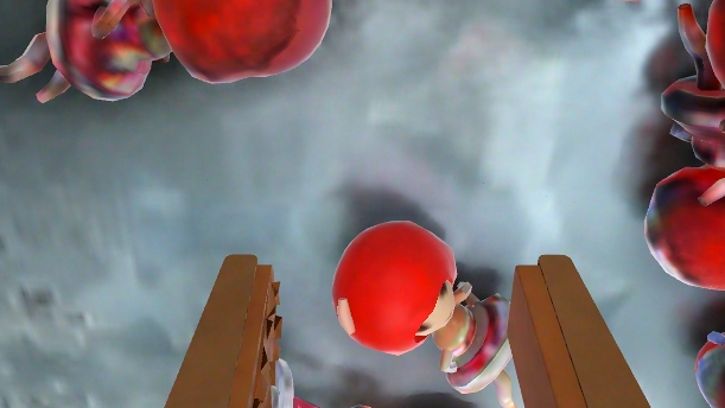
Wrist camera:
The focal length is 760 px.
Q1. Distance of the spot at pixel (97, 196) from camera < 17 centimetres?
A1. yes

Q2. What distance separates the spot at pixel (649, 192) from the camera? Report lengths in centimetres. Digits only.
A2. 12.2

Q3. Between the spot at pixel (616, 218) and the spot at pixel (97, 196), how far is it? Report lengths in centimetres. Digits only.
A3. 8.4

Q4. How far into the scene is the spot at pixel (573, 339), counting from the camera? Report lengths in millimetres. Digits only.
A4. 87

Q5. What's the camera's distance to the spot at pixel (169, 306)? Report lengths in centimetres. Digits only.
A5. 13.9

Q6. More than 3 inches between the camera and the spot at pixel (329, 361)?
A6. yes

